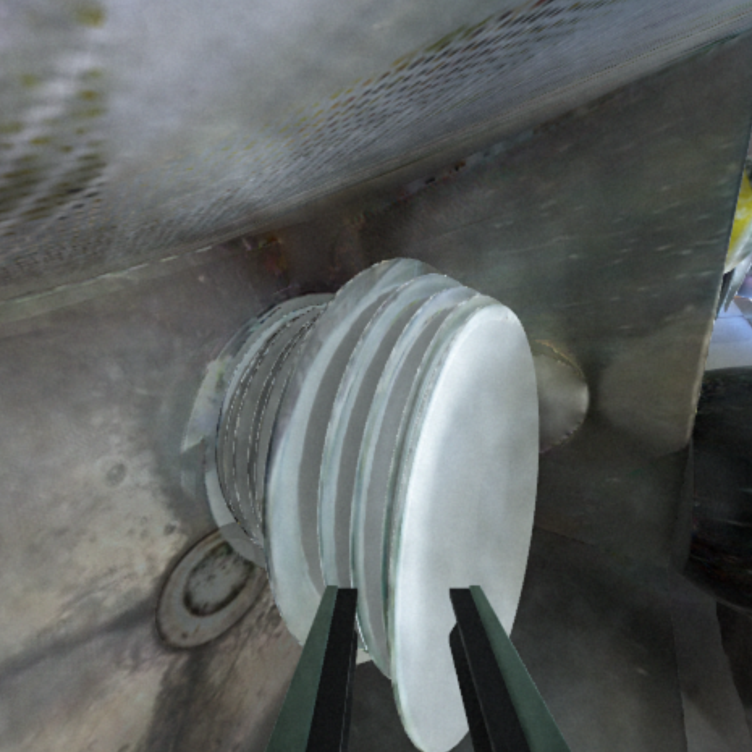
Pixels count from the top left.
How much approach distance remains between the fingertips and the surface at [50, 673]?
[A] 125 mm
[B] 58 mm
[C] 13 mm
[D] 27 mm

B

Would the hand remain short of the surface at [528, 542] following a 80 mm forward move along its axis?
[A] No
[B] Yes

B

Estimate the left/right move needed to align the gripper with the surface at [50, 673].
[A] right by 204 mm
[B] left by 204 mm

B

right shift needed to reach the surface at [528, 542]?
[A] No
[B] Yes

B

